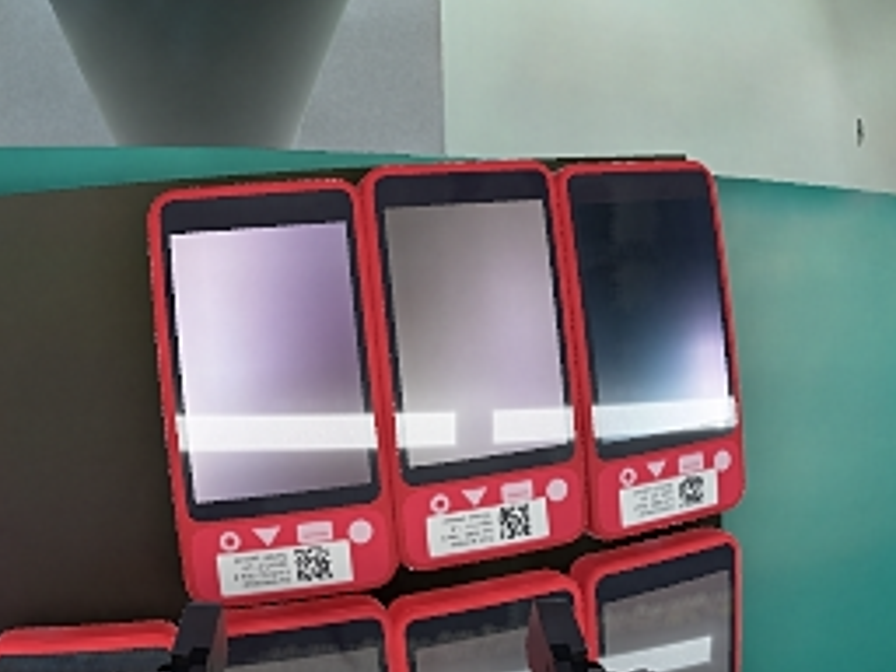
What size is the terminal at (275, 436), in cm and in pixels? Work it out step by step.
Real size ≈ 11.9 cm
Opposite edges: (251, 186), (291, 598)
Size in pixels = √((291 - 251)² + (598 - 186)²) = 414 px
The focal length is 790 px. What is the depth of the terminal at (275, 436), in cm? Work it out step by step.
Depth = focal length · real size / size in pixels = 790 · 11.9 / 414 = 22.7 cm
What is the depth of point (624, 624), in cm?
23.3
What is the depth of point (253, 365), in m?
0.218
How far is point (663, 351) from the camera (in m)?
0.244
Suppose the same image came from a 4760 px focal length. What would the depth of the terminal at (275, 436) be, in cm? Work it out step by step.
Depth = focal length · real size / size in pixels = 4760 · 11.9 / 414 = 136.8 cm
